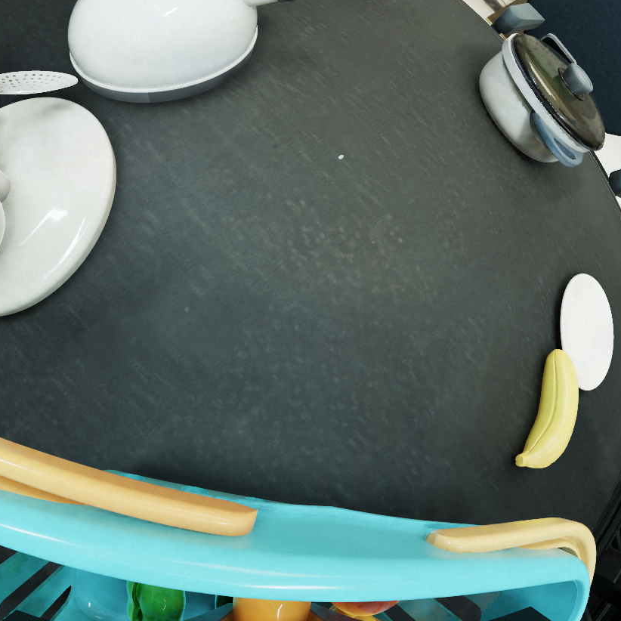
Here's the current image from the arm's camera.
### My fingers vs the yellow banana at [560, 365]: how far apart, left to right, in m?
Right: 0.206 m.

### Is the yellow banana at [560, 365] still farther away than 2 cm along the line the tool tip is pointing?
Yes.

